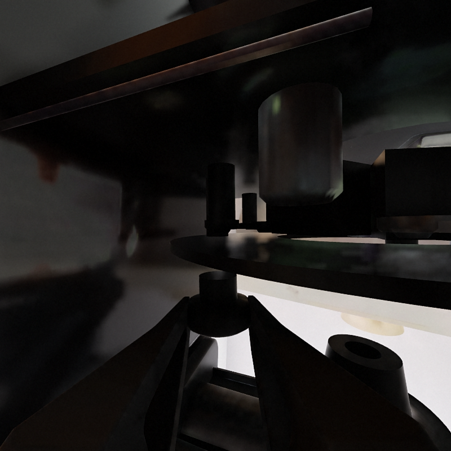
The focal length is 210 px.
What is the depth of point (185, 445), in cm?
12.5
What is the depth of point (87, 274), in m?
0.082
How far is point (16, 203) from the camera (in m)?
0.060
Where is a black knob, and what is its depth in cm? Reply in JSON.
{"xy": [212, 318], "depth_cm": 9.1}
